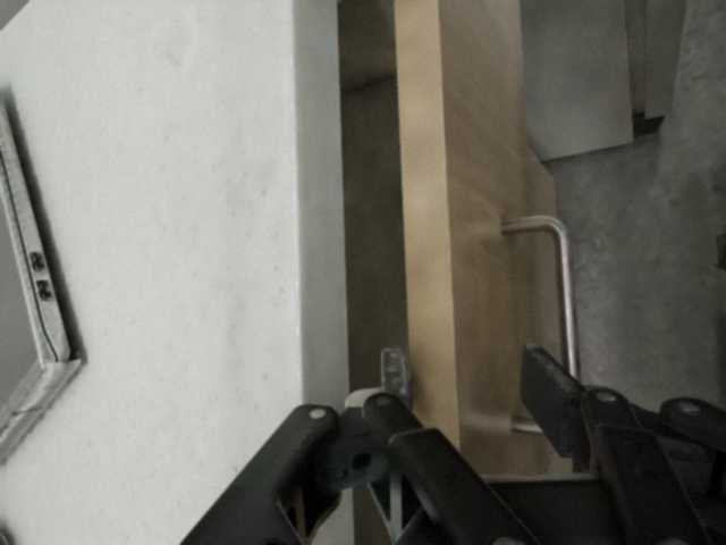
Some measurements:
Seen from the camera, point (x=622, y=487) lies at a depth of 0.08 m.
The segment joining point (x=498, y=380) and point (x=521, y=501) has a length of 0.12 m.
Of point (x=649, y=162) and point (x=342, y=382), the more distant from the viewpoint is point (x=649, y=162).
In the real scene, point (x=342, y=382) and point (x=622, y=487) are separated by 0.10 m, point to point.
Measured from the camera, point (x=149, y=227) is 0.20 m away.
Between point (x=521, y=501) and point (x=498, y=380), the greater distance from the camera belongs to point (x=498, y=380).
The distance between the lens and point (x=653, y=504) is 0.07 m.
